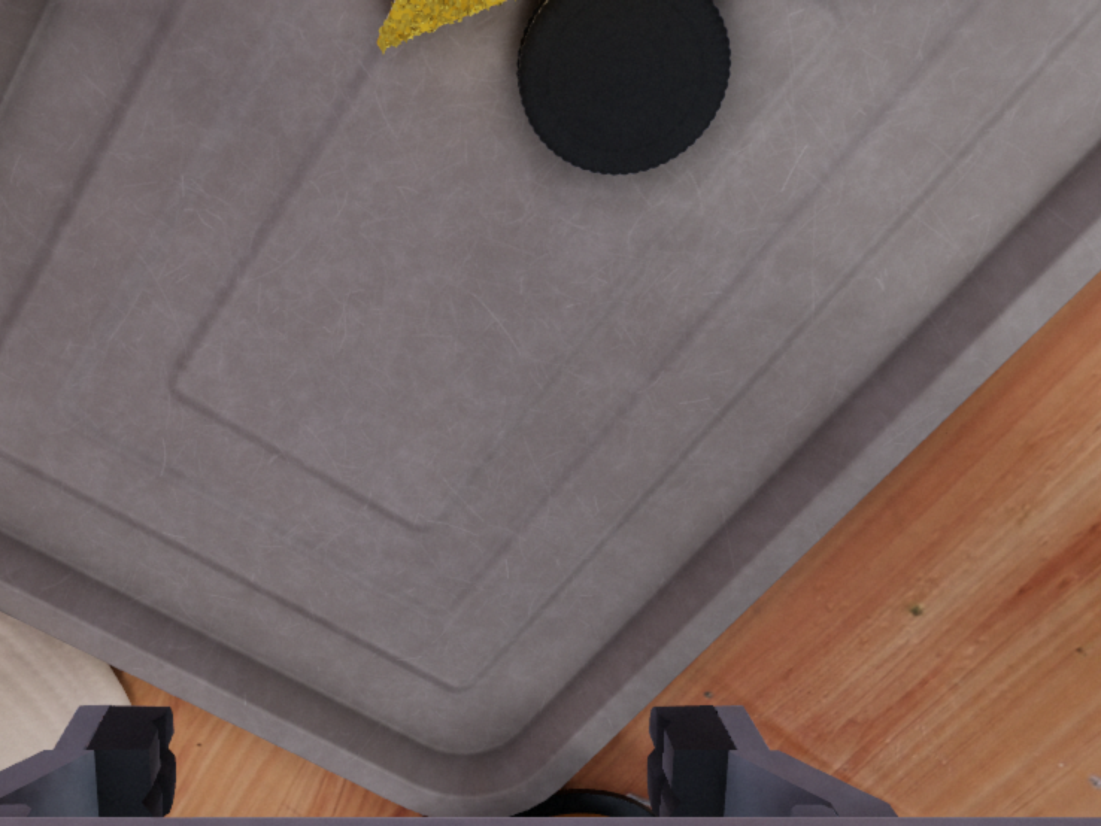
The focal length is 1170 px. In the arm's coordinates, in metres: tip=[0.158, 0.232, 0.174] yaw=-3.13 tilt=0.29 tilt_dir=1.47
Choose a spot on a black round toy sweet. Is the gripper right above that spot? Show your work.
Black round toy sweet: at (655, 105)
Spot straight below the gripper: (429, 368)
Gap right in the picture: about 0.051 m
Gap up in the picture: about 0.073 m
Picture right, in the arm's axes = (cos(yaw), sin(yaw)) = (cos(-3.13), sin(-3.13)) = (-1.000, -0.012)
Picture up, in the arm's axes = (-sin(yaw), cos(yaw)) = (0.012, -1.000)
Move = gap right * picture right + gap up * picture up = 0.051 * (-1.000, -0.012) + 0.073 * (0.012, -1.000) = (-0.050, -0.074) m
Target = tip + move = (0.158, 0.232) + (-0.050, -0.074) = (0.108, 0.158) m
Distance to move = sqrt((-0.050)^2 + (-0.074)^2) = 0.089 m
Lined up (within 0.02 m)? 0.089 >= 0.02, so no
